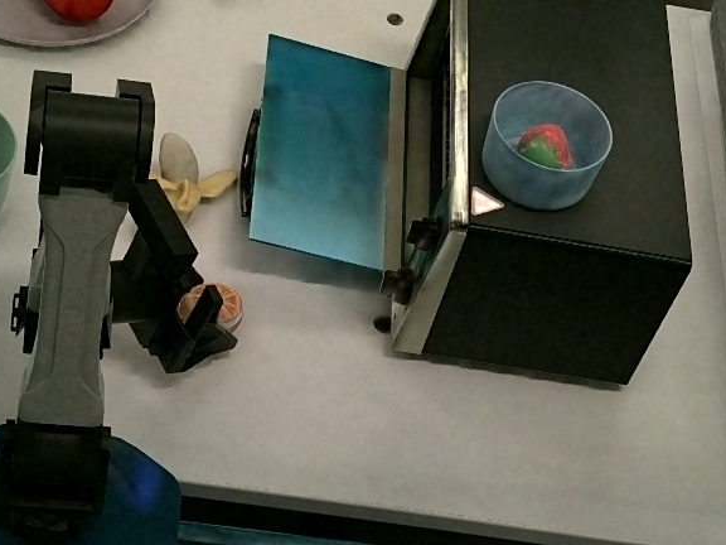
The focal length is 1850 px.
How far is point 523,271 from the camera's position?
5.553 ft

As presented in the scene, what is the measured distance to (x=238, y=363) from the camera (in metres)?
1.76

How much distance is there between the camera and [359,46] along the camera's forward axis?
207.3 cm

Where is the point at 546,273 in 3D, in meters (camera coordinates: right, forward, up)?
(0.168, 1.693, -0.001)

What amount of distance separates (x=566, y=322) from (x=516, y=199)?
14.6cm

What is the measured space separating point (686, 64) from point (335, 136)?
1.636 feet

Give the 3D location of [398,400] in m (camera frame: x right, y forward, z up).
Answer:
(0.034, 1.772, -0.123)

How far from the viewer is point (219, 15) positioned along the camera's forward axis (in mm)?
2058

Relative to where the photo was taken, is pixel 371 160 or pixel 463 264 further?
pixel 371 160

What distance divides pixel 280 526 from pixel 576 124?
2.721ft

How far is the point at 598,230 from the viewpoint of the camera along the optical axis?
1681mm

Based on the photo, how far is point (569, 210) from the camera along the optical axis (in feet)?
5.54

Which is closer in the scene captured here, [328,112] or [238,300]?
[238,300]

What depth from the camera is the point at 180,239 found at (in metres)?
1.60

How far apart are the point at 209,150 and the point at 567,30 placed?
390 mm

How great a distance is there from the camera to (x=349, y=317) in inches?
71.84

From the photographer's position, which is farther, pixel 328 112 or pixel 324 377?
pixel 328 112
